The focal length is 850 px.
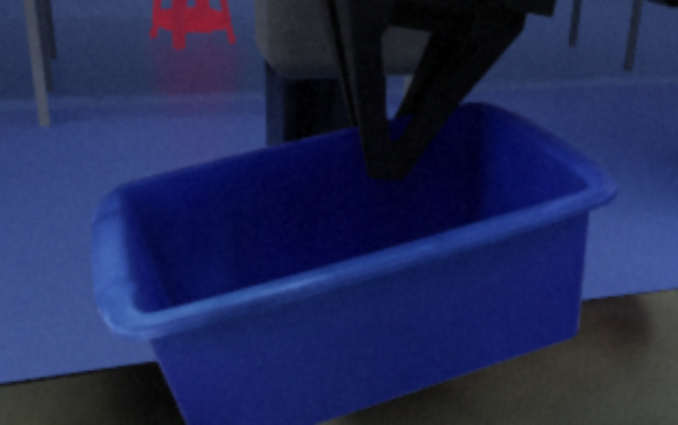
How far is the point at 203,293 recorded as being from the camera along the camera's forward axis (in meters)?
0.33

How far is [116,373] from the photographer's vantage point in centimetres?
39.7

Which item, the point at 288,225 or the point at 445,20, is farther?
the point at 288,225

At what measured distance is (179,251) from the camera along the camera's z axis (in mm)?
320

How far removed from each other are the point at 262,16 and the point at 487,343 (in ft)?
1.54

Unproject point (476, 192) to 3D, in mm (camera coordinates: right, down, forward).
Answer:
(56, -8, 342)

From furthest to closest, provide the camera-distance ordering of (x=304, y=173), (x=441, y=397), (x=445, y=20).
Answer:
(x=441, y=397) → (x=304, y=173) → (x=445, y=20)

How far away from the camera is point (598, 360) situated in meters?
0.41

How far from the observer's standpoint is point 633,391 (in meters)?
0.38

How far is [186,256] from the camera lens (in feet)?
1.05

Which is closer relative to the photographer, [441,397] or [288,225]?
[288,225]

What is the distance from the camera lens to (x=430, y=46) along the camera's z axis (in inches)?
13.20

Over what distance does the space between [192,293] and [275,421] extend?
0.282ft

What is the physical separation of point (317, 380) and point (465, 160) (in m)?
0.12

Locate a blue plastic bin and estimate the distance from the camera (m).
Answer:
[299, 301], 0.240 m

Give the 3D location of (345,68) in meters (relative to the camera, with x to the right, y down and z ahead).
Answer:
(0.003, -0.053, 0.319)

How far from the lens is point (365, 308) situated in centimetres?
24.7
